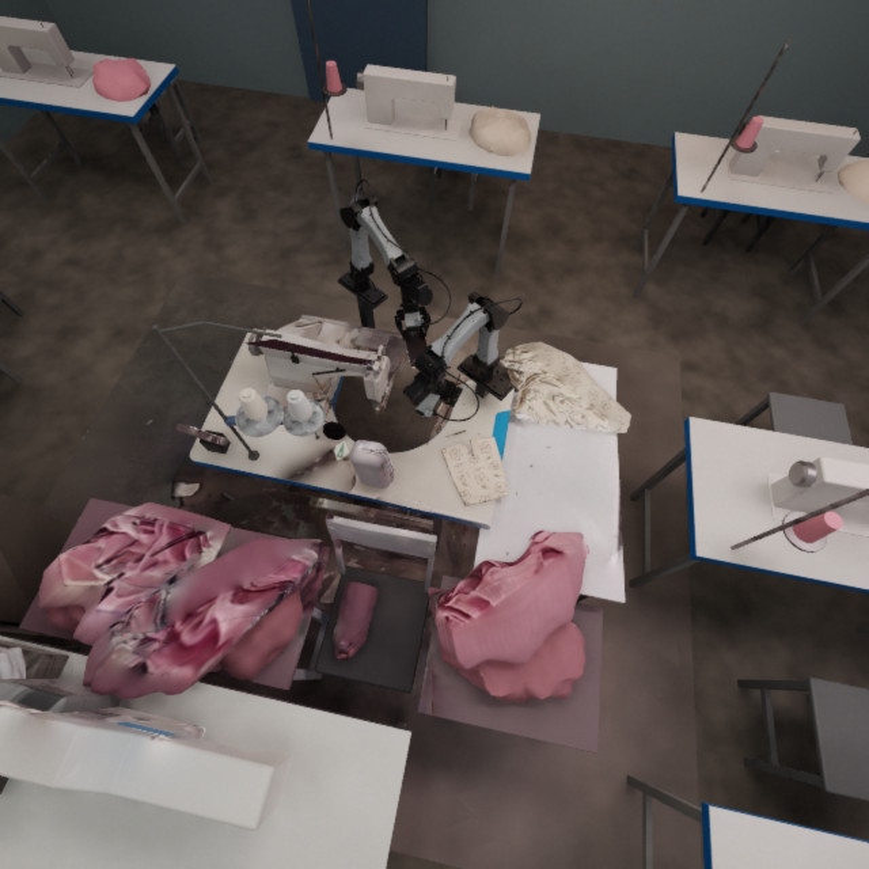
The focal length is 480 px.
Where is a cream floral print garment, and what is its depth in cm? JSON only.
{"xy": [488, 484], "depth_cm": 167.2}
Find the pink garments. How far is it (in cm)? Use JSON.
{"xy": [151, 568], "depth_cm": 150.3}
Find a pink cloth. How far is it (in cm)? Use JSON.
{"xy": [352, 636], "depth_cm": 166.0}
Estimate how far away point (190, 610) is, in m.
1.385
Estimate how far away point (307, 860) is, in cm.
121.0
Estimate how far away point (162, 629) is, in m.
1.334
